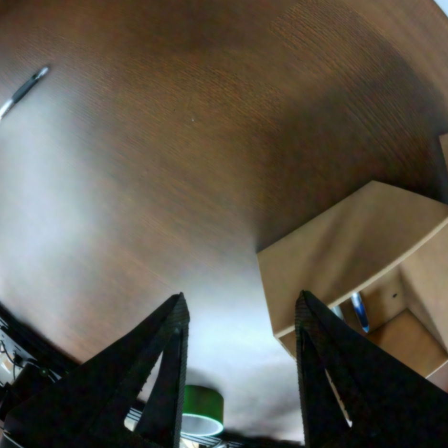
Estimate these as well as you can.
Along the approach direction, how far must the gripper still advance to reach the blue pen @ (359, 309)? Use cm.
8.8 centimeters.
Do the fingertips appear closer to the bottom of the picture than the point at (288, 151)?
Yes.
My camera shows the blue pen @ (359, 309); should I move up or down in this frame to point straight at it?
Down.
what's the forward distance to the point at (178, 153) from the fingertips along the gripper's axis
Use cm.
11.7 centimeters.
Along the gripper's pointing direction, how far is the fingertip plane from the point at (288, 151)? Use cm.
12.1 centimeters.
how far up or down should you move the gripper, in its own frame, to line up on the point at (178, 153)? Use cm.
Up by 4.1 centimeters.
